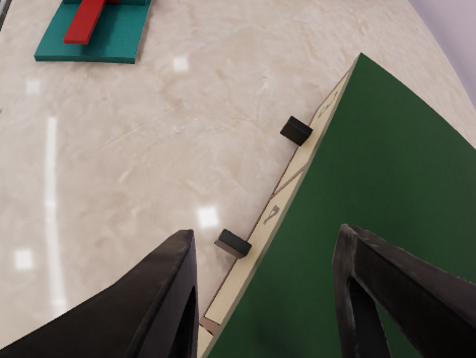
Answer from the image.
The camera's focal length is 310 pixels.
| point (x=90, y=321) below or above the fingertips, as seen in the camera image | below |
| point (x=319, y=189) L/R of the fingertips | right |
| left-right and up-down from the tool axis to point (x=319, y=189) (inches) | right 1.6, down 1.2 |
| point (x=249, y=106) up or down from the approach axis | down |
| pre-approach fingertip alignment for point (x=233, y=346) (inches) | left 0.3, down 3.0 |
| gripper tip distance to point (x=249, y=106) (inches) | 9.2 |
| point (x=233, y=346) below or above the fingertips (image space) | below |
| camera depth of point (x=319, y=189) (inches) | 6.7 |
